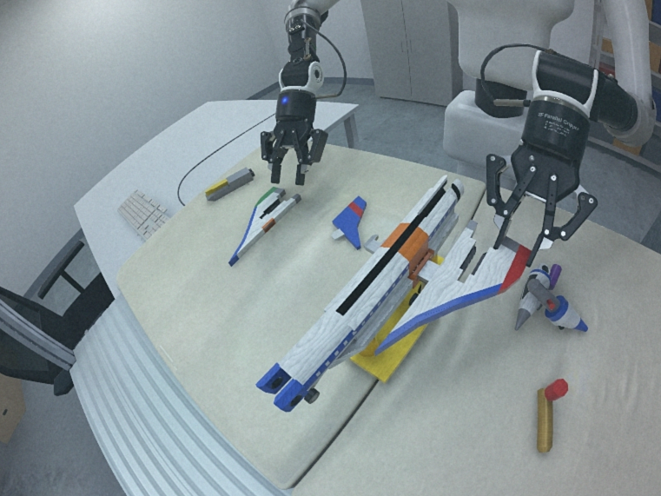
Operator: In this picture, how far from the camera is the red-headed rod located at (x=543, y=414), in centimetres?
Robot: 23.6cm.
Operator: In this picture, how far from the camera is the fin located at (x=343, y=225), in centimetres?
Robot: 50.8cm.
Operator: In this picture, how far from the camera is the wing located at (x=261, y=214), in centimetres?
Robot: 56.8cm.
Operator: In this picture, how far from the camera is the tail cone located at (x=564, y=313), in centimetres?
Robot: 28.6cm.
